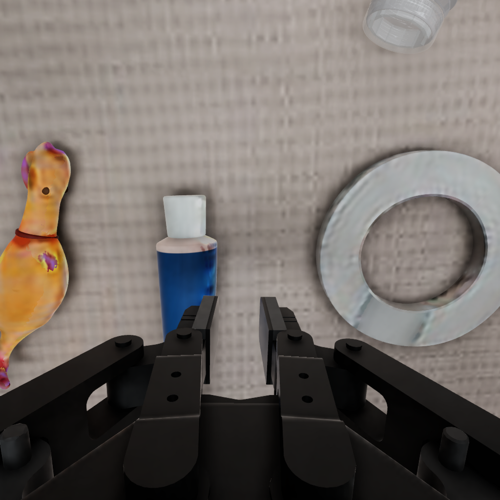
Homework: given the wrist camera view, must the robot's hand move up or down to point directly at the light grey tape roll at (x=341, y=221)?
Up, in the image.
Homework: given the wrist camera view, must the robot's hand move up or down to point directly at the clear bottle cap at (x=395, y=24)?
Up, in the image.
Homework: given the wrist camera view, must the robot's hand move up or down to point directly at point (x=211, y=235)?
Up, in the image.
Homework: given the wrist camera view, must the robot's hand move up or down to point directly at point (x=246, y=82)?
Up, in the image.
